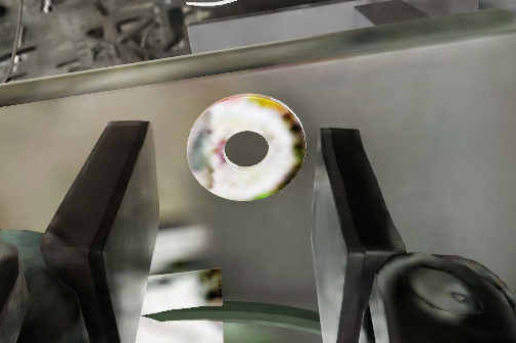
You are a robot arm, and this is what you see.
* **true width of the washer at (x=267, y=172):** 0.022 m.
* **sensor-to-washer at (x=267, y=172) distance:** 0.097 m.
